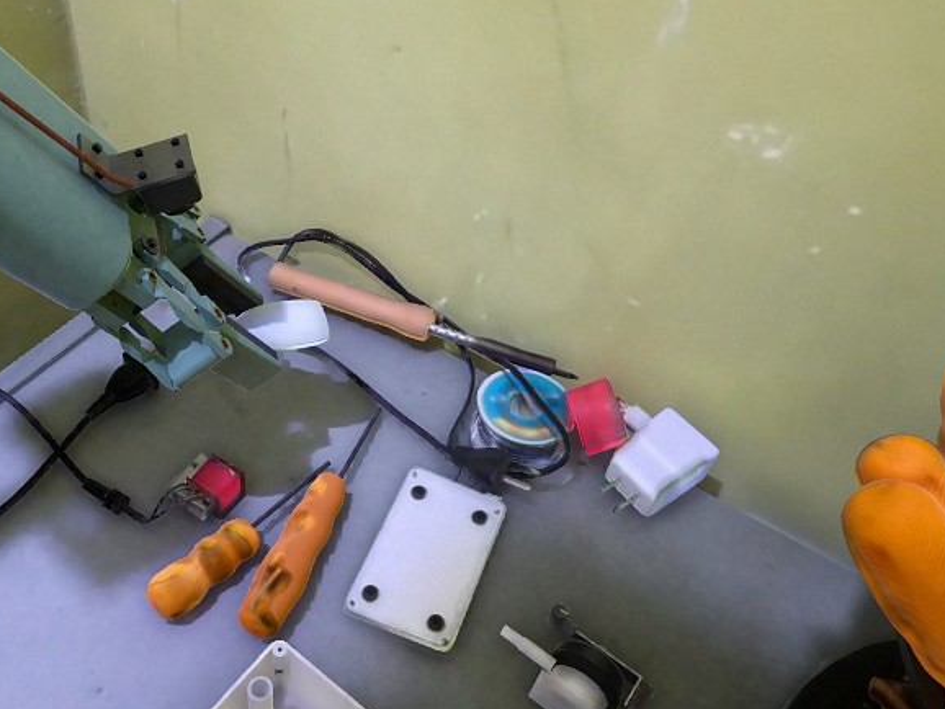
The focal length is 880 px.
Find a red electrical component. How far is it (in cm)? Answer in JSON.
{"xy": [218, 479], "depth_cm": 46.6}
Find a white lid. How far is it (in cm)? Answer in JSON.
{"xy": [437, 572], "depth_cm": 44.9}
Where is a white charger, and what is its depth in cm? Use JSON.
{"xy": [666, 458], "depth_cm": 47.3}
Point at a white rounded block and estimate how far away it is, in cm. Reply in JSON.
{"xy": [290, 325], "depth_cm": 44.9}
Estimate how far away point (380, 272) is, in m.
0.57
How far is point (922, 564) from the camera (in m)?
0.20
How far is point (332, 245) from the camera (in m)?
0.58
